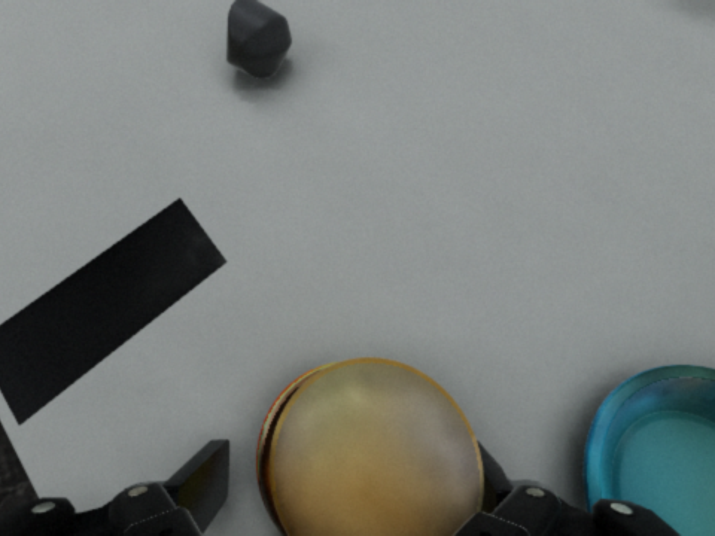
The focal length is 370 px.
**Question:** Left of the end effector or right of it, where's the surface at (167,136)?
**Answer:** left

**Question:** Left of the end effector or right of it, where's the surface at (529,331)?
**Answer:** right

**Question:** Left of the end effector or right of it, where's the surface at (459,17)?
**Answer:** right

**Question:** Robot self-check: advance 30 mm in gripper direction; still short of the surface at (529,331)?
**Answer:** no

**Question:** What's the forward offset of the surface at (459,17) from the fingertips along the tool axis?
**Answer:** 7.5 cm

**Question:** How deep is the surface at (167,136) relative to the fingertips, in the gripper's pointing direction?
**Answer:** 4.8 cm

